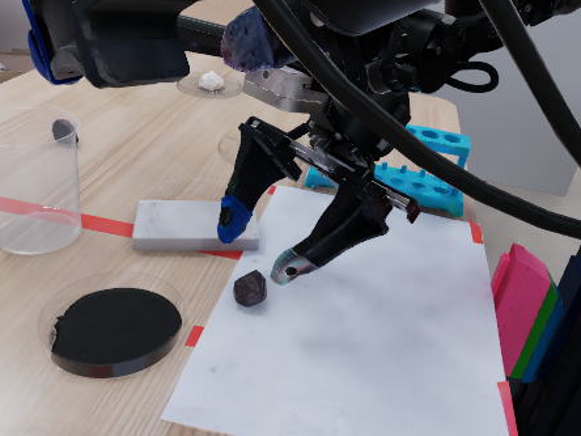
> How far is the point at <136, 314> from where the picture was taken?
38.1 cm.
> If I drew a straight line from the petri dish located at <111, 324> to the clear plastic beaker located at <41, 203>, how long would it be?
10.8 cm.
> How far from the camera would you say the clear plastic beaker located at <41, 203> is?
40.7 cm.
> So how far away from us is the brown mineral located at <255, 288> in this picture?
39.3 cm.
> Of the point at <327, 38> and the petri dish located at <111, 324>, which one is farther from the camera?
The petri dish located at <111, 324>.
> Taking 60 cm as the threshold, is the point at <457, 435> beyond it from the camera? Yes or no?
No.
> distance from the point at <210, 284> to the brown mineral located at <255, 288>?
4.4 cm.
